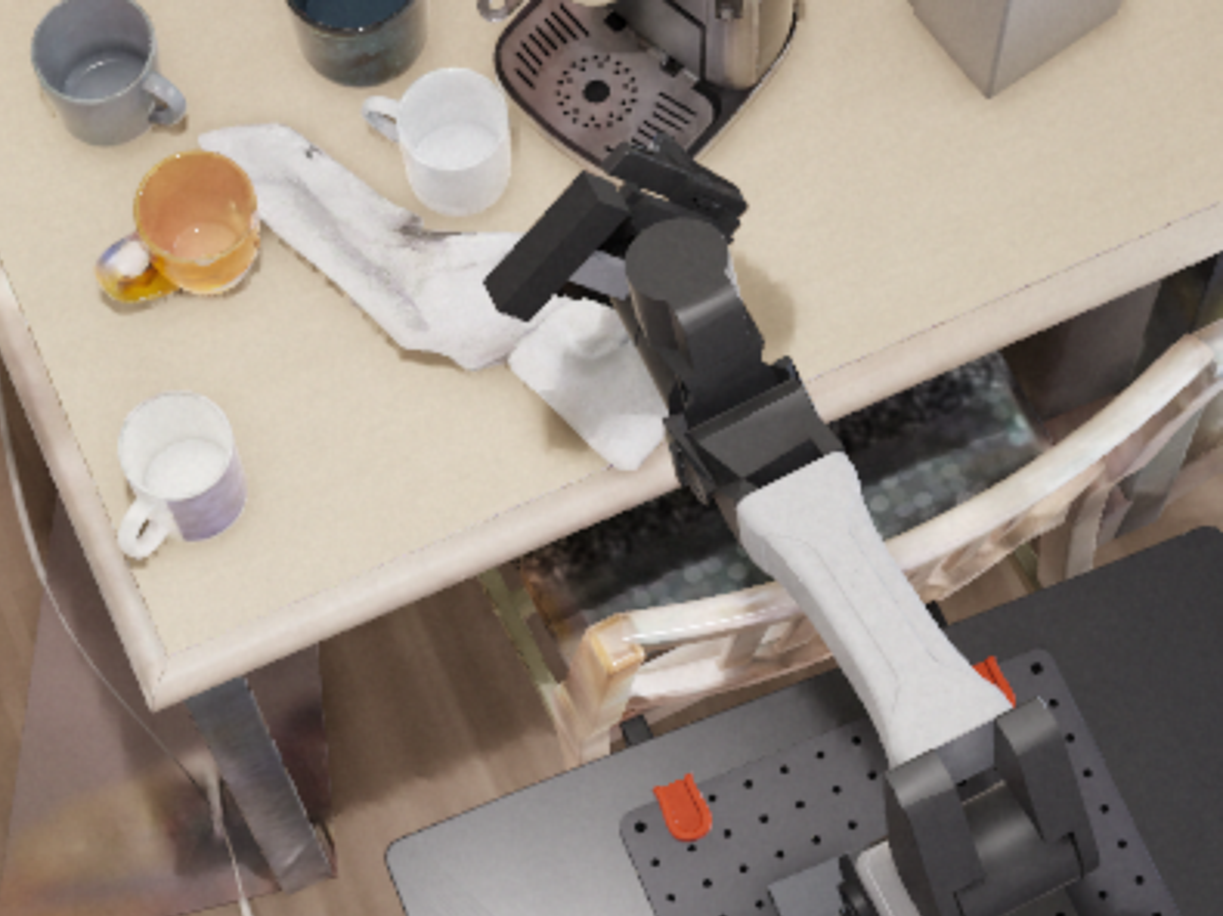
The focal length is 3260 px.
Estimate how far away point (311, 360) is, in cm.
228.0
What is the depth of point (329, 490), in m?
2.249
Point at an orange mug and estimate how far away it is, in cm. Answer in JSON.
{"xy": [190, 205], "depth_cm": 229.8}
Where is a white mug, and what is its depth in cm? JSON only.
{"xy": [438, 159], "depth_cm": 231.0}
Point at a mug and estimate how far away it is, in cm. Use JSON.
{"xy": [187, 431], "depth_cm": 224.9}
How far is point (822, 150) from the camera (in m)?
2.282
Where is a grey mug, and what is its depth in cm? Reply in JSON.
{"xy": [103, 85], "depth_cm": 236.1}
